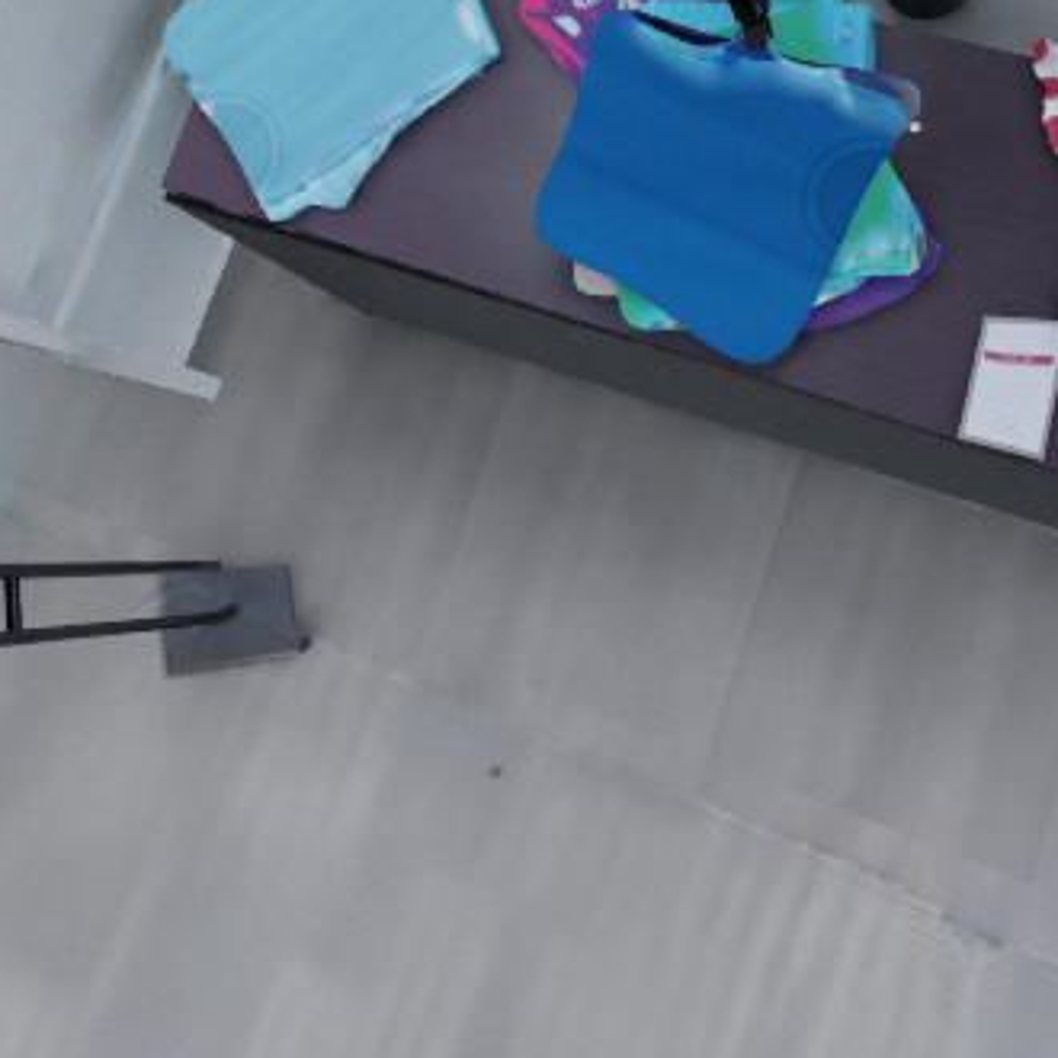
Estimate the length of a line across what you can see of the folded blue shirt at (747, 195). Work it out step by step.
Physical size: about 29.0 cm
Edge pixels: (564, 134), (849, 229)
Size in the image = sqrt((849 - 564)^2 + (229 - 134)^2) = 300 px
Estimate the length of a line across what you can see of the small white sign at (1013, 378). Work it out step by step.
Physical size: about 13.3 cm
Edge pixels: (1000, 448), (1026, 317)
Size in the image = sqrt((1026 - 1000)^2 + (448 - 317)^2) = 134 px
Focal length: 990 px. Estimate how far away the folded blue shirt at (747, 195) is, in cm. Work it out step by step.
Depth = focal length * physical size / size in the image = 990 * 29.0 / 300 = 95.7 cm
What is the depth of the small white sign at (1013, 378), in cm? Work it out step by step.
Depth = focal length * physical size / size in the image = 990 * 13.3 / 134 = 98.3 cm
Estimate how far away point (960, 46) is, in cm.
102.6
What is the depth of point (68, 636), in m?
1.339
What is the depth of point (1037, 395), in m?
0.952
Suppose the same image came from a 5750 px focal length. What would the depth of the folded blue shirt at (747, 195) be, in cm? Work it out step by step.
Depth = focal length * physical size / size in the image = 5750 * 29.0 / 300 = 555.8 cm
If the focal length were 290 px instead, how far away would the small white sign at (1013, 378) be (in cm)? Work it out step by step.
Depth = focal length * physical size / size in the image = 290 * 13.3 / 134 = 28.8 cm
